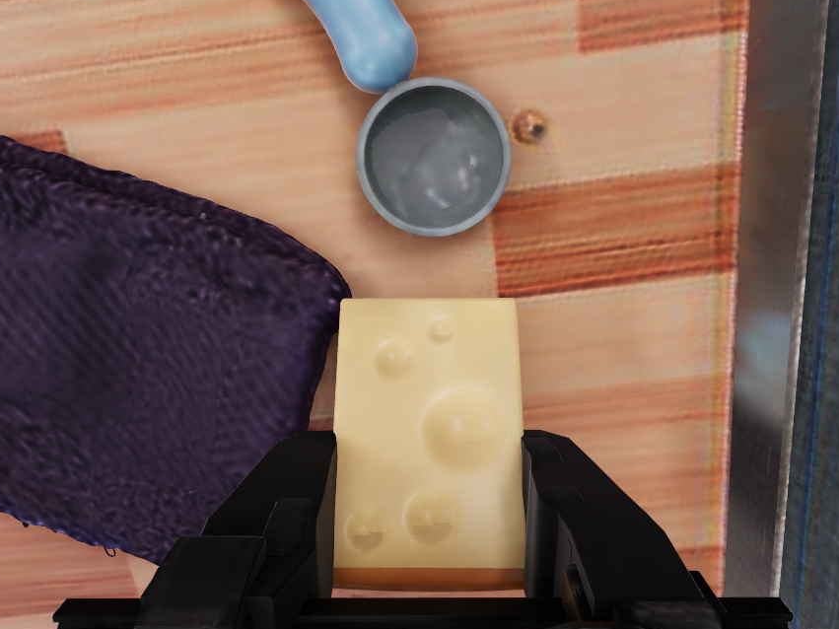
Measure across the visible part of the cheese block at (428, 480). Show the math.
Physical size ≈ 5.7 cm
Edges: (428, 297), (428, 592)
Apparent size = 592 - 297 = 295 px
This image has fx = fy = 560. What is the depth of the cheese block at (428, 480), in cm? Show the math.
Depth = focal length * physical size / apparent size = 560 * 5.7 / 295 = 10.8 cm
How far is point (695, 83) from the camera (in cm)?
14.2
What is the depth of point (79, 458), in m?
0.159
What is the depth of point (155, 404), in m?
0.155
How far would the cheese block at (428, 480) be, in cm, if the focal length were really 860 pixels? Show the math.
Depth = focal length * physical size / apparent size = 860 * 5.7 / 295 = 16.6 cm
